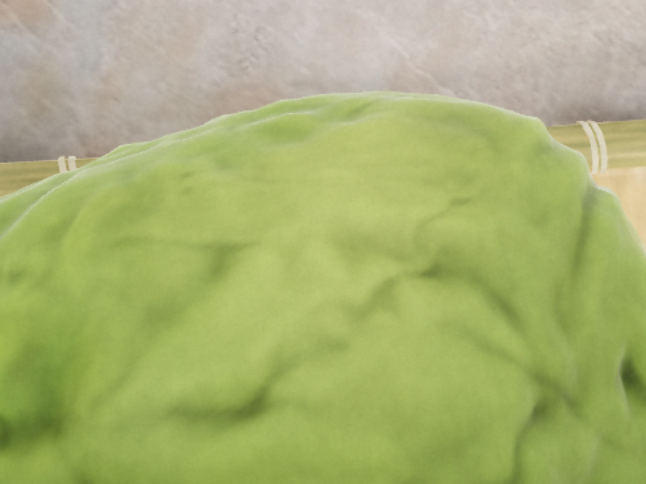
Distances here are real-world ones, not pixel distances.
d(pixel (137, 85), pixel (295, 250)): 12.8 centimeters
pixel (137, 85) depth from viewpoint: 17.5 centimeters
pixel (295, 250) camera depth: 5.6 centimeters
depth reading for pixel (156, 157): 6.6 centimeters
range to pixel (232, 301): 5.3 centimeters
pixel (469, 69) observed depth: 18.2 centimeters
